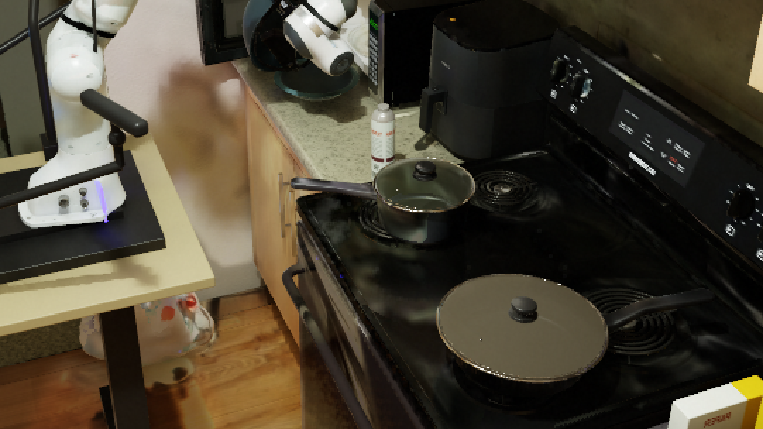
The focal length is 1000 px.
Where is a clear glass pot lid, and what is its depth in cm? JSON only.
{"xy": [419, 185], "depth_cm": 190.8}
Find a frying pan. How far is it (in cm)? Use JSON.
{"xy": [704, 295], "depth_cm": 166.8}
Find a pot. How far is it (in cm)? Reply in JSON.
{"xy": [415, 225], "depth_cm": 188.9}
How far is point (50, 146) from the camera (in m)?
2.398
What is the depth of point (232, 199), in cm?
308.5
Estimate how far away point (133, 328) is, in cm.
210.9
